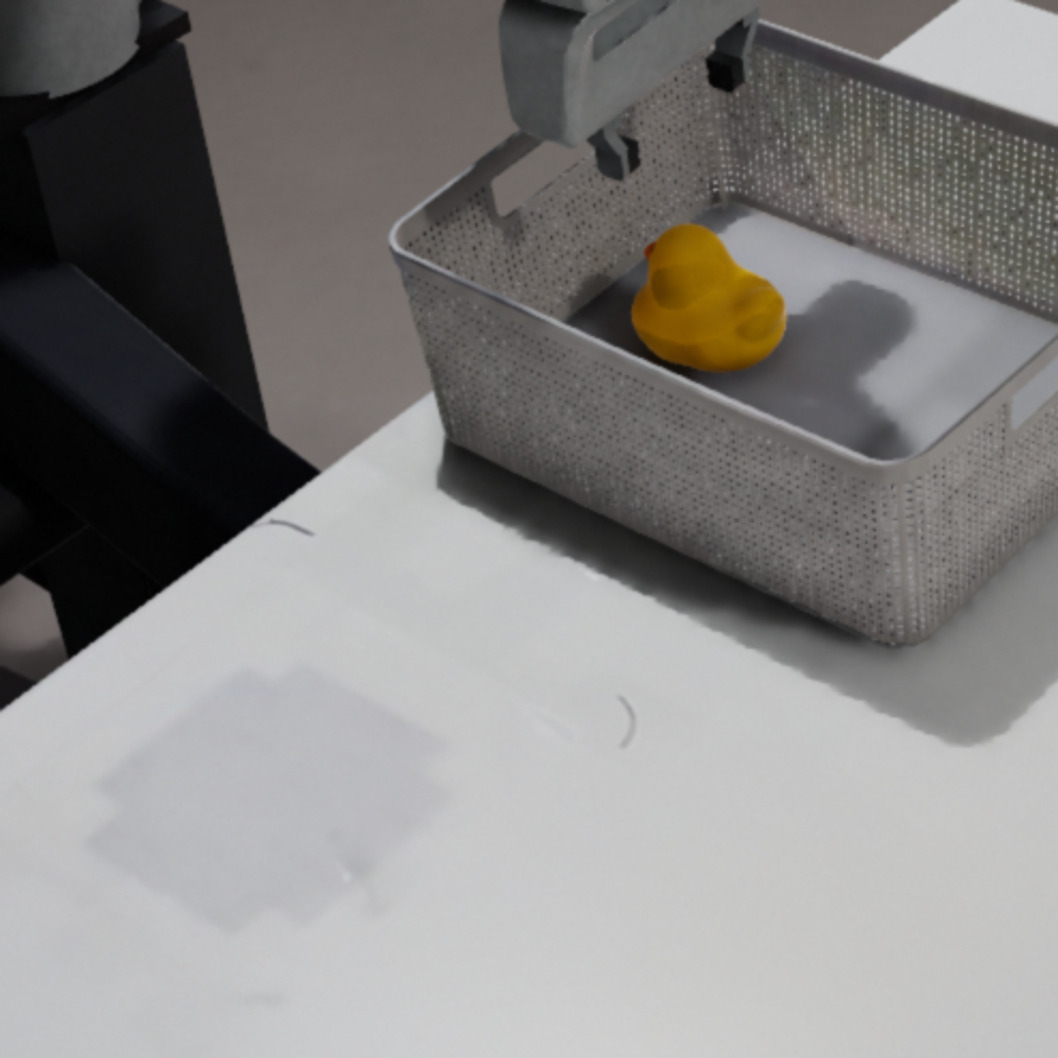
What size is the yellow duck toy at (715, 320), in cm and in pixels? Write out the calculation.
True size ≈ 8.1 cm
Endpoints: (646, 260), (760, 360)
Size in the image = √((760 - 646)² + (360 - 260)²) = 152 px
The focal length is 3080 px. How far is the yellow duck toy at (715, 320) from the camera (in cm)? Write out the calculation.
Depth = focal length · true size / size in the image = 3080 · 8.1 / 152 = 164.1 cm
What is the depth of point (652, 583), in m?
1.535
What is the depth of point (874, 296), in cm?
170.2
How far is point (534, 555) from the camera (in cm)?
156.0
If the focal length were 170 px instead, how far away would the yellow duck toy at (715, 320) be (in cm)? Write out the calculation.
Depth = focal length · true size / size in the image = 170 · 8.1 / 152 = 9.1 cm
